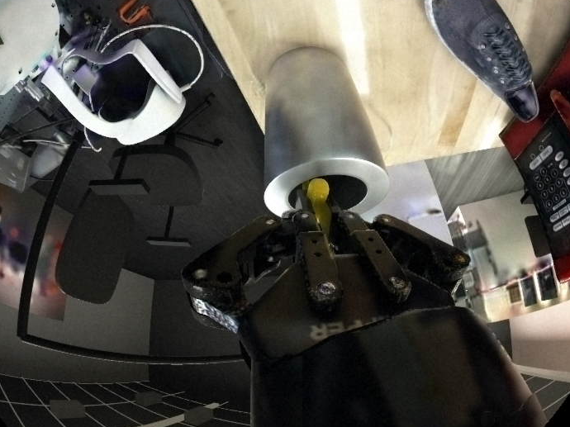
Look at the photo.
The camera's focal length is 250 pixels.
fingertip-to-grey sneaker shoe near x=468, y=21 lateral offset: right: 15.3 cm
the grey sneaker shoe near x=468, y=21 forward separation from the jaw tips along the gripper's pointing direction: 2.4 cm
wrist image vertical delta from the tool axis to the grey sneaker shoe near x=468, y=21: up: 16.7 cm
